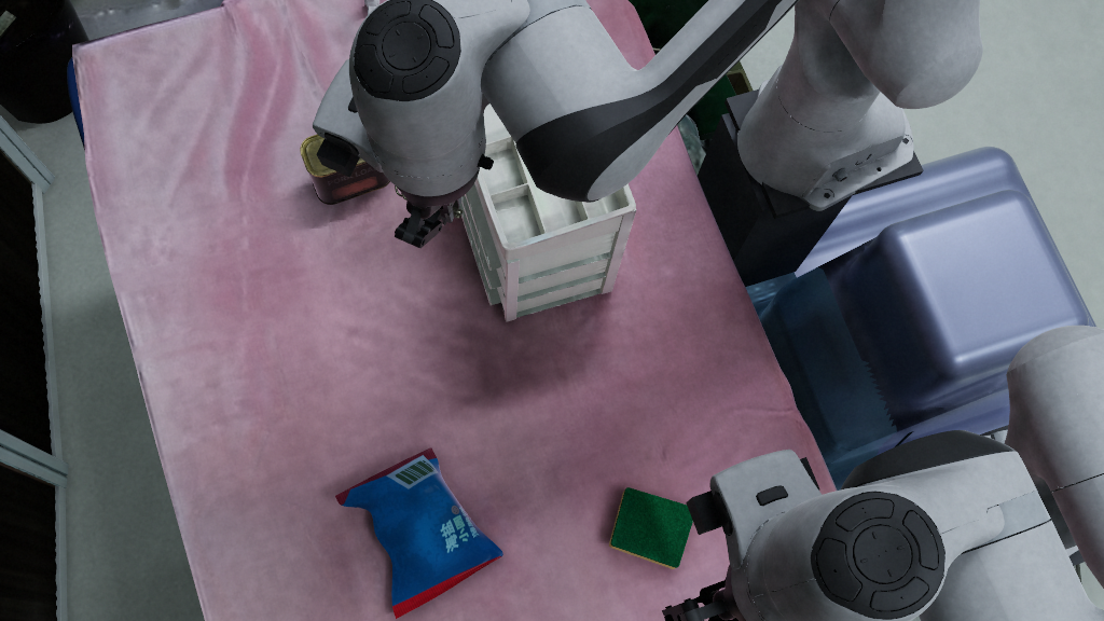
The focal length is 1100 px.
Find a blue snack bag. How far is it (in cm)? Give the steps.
Pixel: (436, 528)
Edges: (390, 467), (450, 588)
Size in pixels = √((450 − 390)² + (588 − 467)²) = 135 px
Actual size ≈ 14.7 cm
Depth = focal length × actual size ÷ size in pixels = 1100 × 14.7 ÷ 135 = 119.8 cm
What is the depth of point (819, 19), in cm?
112.3
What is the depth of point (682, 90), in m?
0.721
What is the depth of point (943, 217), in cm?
134.9
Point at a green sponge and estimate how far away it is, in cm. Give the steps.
Pixel: (660, 523)
Edges: (616, 517), (687, 539)
Size in pixels = √((687 − 616)² + (539 − 517)²) = 74 px
Actual size ≈ 8.2 cm
Depth = focal length × actual size ÷ size in pixels = 1100 × 8.2 ÷ 74 = 121.9 cm
